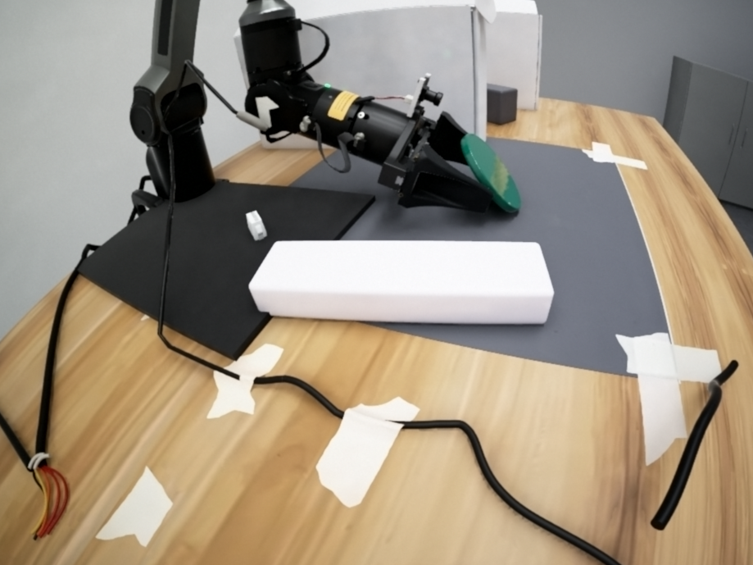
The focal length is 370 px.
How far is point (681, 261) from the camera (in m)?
0.27
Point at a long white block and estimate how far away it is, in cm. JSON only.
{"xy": [363, 293], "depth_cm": 22.5}
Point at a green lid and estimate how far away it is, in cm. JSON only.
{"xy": [482, 168], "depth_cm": 30.2}
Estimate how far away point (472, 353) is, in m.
0.22
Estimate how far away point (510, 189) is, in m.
0.34
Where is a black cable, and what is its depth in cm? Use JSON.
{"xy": [472, 436], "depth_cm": 16.8}
